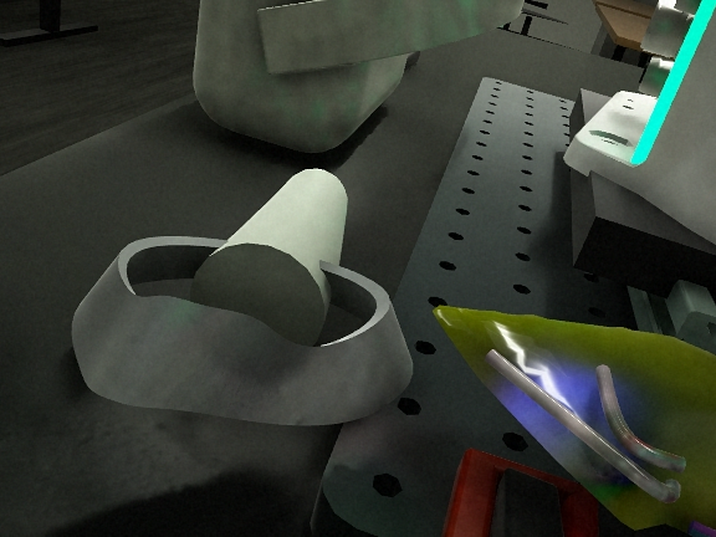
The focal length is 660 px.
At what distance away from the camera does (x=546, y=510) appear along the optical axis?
11.9 cm

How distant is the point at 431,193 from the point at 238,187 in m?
0.09

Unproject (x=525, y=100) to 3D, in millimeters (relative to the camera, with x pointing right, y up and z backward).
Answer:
(121, 121, -476)

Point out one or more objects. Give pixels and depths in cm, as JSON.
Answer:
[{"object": "controller", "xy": [238, 351], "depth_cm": 11.6}]

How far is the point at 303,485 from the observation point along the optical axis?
143 mm

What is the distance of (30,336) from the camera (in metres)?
0.17

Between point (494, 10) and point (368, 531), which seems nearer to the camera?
point (368, 531)

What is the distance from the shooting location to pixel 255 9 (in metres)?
0.27

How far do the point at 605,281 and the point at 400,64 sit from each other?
0.653ft

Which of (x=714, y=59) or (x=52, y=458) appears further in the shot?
(x=714, y=59)

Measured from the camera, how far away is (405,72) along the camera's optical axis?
1.722 feet

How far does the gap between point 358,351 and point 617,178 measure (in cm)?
12.9

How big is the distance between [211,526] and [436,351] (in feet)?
0.24

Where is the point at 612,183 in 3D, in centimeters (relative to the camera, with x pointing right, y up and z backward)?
(8.5, 2.8, -21.9)

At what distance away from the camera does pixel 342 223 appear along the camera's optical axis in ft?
0.69

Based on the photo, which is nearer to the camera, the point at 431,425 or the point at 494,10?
the point at 431,425

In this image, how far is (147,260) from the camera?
0.16 metres

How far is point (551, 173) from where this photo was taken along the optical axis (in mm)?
335
